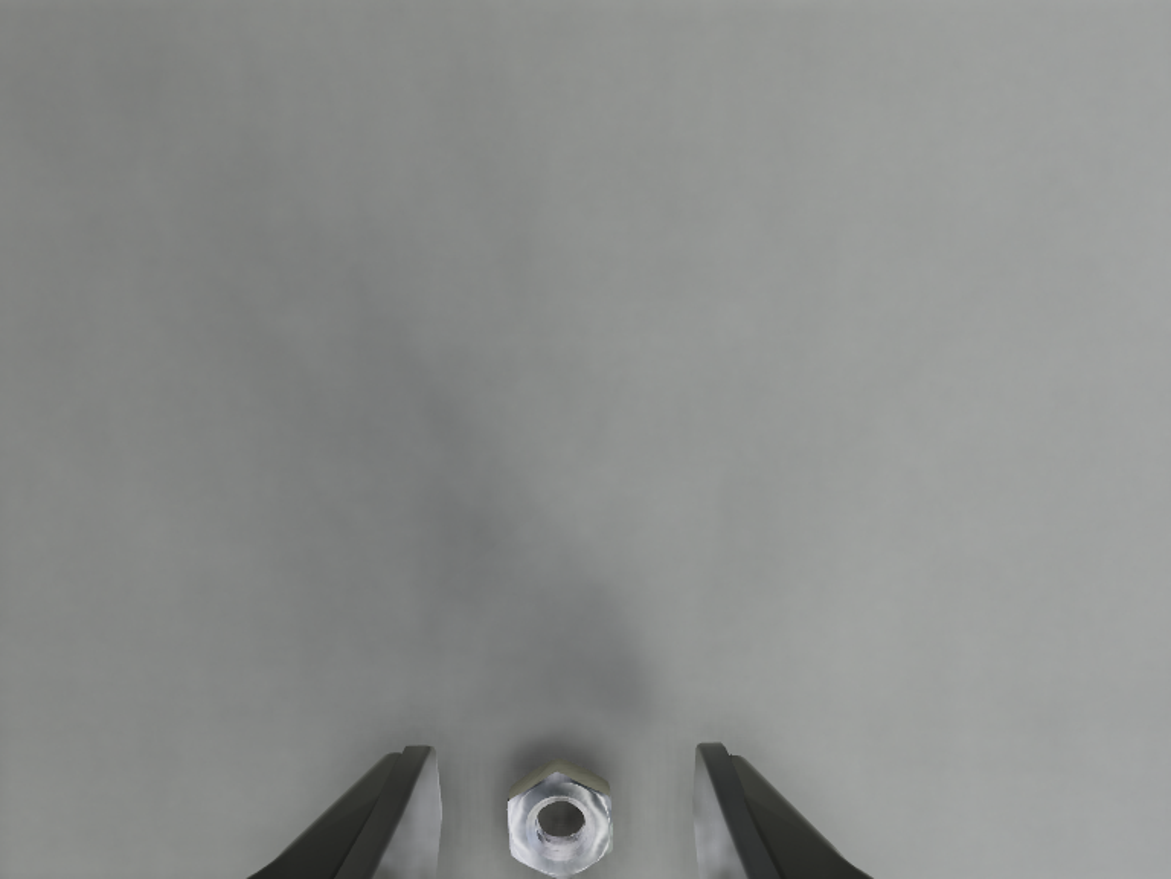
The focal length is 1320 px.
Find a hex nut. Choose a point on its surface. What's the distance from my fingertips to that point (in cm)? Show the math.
Where the fingertips would meet: at (560, 735), depth ~ 13.8 cm
Hex nut: at (564, 866), depth ~ 16.1 cm
Forward = object depth - fingertip depth = 16.1 - 13.8 = 2.3 cm
Right of the fingertips ~ 0.0 cm
Down from the fingertips ~ 2.1 cm
Total distance = sqrt(forward**2 + right**2 + down**2) = sqrt(2.3**2 + 0.0**2 + 2.1**2) = 3.1 cm
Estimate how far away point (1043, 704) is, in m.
0.162
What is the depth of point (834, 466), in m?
0.157
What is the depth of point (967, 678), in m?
0.162
